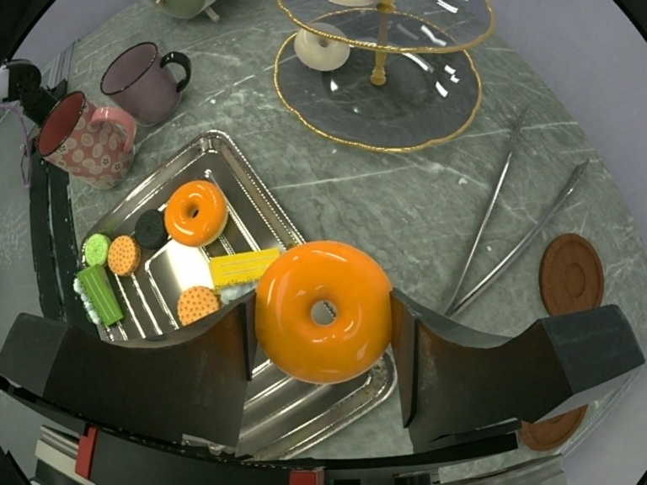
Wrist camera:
The horizontal offset in the image from the tool tip to the green cookie at (95, 247) is 27.5 centimetres to the left.
Lining my fingers up with the brown wooden coaster at (558, 283) takes a sideways move of 25.5 centimetres to the right.
The horizontal offset in the image from the tool tip to the purple mug at (131, 88) is 22.2 centimetres to the left.
